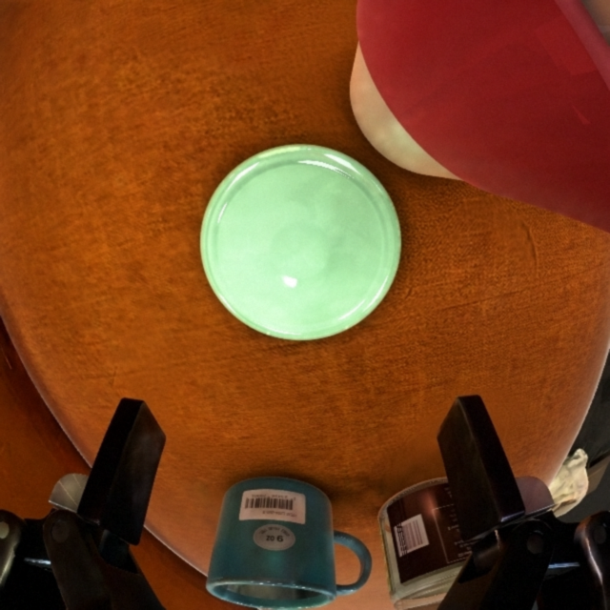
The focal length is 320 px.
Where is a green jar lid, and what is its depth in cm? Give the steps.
Location: (307, 253)
Edges: (200, 242), (401, 242)
Span in the image = 401 - 200 = 201 px
Actual span ~ 8.3 cm
Distance from the camera = focal length * actual span / span in the image = 320 * 8.3 / 201 = 13.2 cm
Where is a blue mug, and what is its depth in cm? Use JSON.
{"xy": [255, 542], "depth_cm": 14.5}
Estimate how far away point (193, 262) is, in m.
0.138
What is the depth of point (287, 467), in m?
0.194
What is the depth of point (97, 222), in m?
0.130
